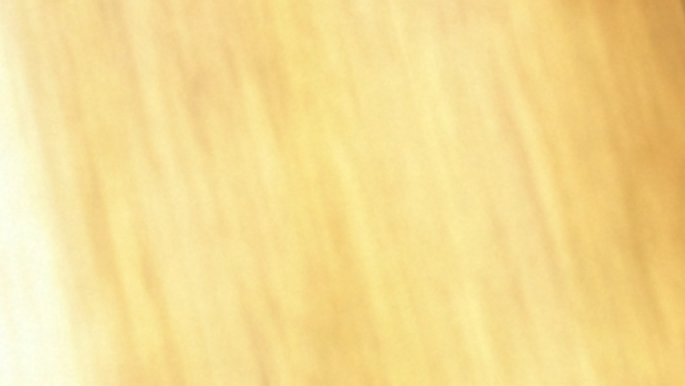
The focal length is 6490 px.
Operator: Please determine how far apart the surface at <138, 72> and the surface at <293, 58> are.
Robot: The surface at <138, 72> and the surface at <293, 58> are 0.6 inches apart.
Operator: Camera distance of the surface at <138, 72>?
Robot: In this image, the depth of the surface at <138, 72> is roughly 26.1 inches.
Operator: How far is the surface at <52, 160> from me, looking through this camera?
Robot: The surface at <52, 160> lies at roughly 26.0 inches from the camera.
Operator: distance from camera to the surface at <407, 122>?
Robot: The distance between the lens and the surface at <407, 122> is 25.9 inches.
Operator: Quick one: depth of the surface at <293, 58>?
Robot: The surface at <293, 58> lies at roughly 26.1 inches from the camera.
Operator: Give the depth of the surface at <436, 108> relative to the camera.
Robot: From the viewpoint of this photo, the surface at <436, 108> is 25.9 inches away.
